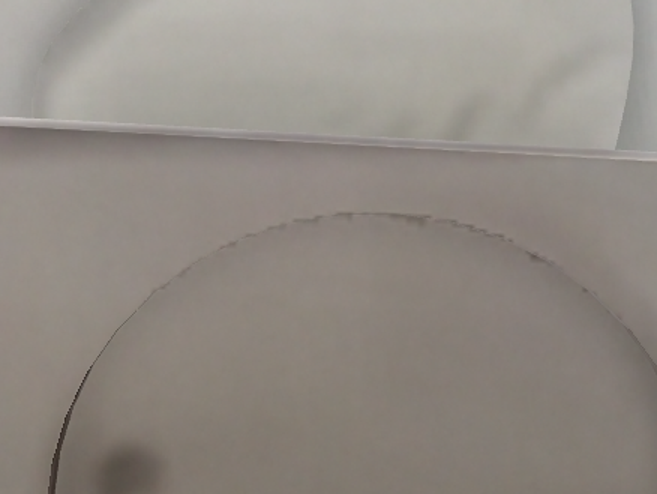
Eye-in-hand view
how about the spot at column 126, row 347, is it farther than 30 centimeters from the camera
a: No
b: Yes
a: No
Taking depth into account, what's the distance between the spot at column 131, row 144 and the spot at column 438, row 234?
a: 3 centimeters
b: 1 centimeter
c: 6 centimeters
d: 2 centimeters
a: 3 centimeters
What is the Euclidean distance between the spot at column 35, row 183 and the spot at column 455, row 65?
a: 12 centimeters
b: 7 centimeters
b: 7 centimeters
